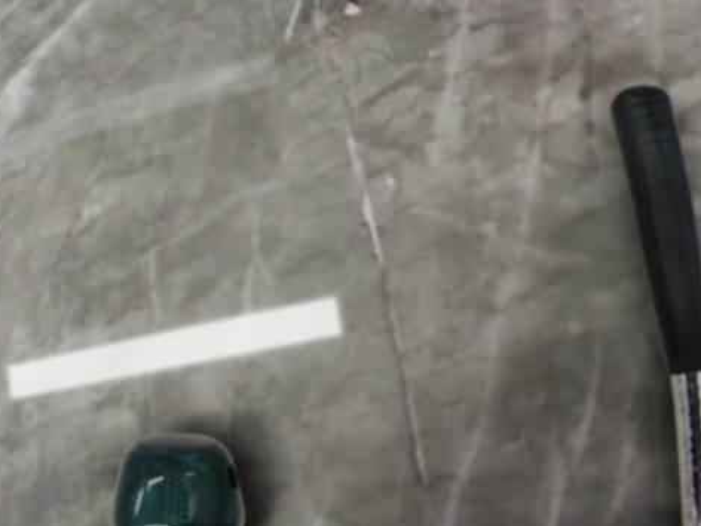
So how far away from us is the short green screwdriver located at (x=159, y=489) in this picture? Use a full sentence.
The camera sees the short green screwdriver located at (x=159, y=489) at a depth of 15.5 centimeters.

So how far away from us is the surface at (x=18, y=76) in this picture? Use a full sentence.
The camera sees the surface at (x=18, y=76) at a depth of 22.7 centimeters.

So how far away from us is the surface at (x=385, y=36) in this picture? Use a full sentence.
The camera sees the surface at (x=385, y=36) at a depth of 21.4 centimeters.

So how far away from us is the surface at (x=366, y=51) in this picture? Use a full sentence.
The camera sees the surface at (x=366, y=51) at a depth of 21.4 centimeters.

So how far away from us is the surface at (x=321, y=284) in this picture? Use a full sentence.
The camera sees the surface at (x=321, y=284) at a depth of 19.9 centimeters.

